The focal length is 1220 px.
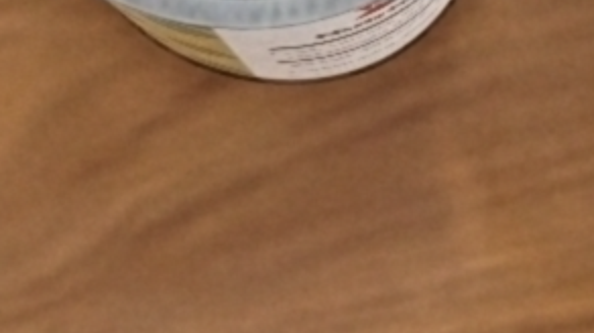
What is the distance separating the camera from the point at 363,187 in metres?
0.190

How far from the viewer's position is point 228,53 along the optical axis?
163 mm

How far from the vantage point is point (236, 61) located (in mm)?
171

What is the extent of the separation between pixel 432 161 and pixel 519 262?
0.021 meters

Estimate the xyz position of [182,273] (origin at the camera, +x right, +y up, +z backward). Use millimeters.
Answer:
(-18, -16, -190)

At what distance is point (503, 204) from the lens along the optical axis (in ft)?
0.618

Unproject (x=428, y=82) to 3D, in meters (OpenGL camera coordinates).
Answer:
(0.020, 0.013, -0.190)

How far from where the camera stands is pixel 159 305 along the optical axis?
0.190m

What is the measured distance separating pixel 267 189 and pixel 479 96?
0.036 m

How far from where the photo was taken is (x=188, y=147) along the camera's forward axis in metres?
0.191

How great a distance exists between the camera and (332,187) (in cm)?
19.0

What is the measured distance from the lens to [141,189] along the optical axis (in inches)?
7.53

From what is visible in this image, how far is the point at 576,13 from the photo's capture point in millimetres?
189

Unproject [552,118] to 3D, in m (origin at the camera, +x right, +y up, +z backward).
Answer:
(0.040, 0.007, -0.189)
